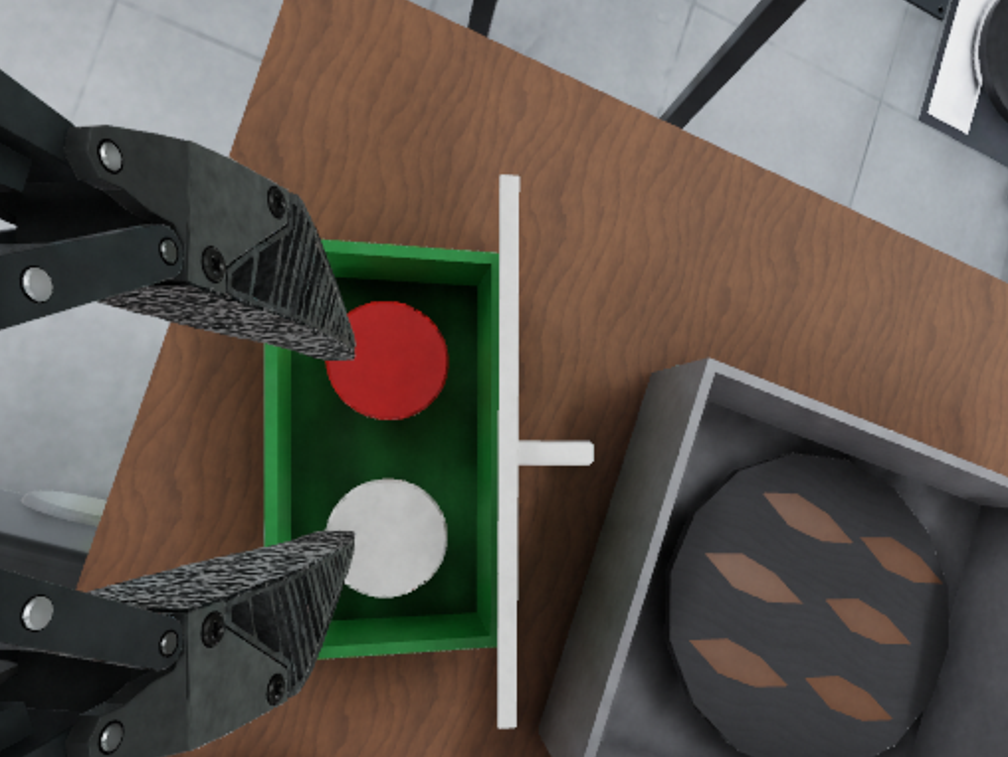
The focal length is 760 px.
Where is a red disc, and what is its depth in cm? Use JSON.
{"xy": [391, 357], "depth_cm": 25.5}
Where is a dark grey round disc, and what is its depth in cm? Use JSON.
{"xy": [801, 595], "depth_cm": 32.2}
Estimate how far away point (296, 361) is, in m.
0.278
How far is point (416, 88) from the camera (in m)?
0.293
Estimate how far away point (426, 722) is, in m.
0.297
